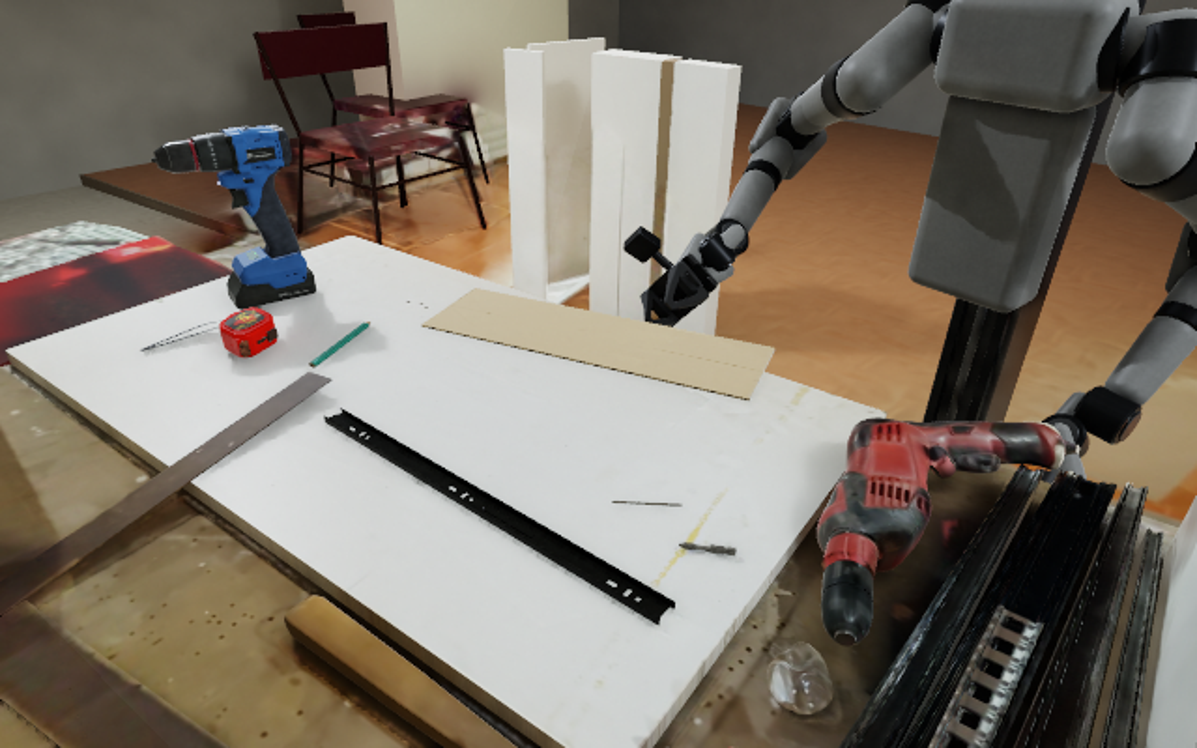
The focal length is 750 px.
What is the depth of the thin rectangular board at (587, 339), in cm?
103.5
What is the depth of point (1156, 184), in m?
0.86
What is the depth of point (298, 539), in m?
0.67
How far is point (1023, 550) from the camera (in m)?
0.63
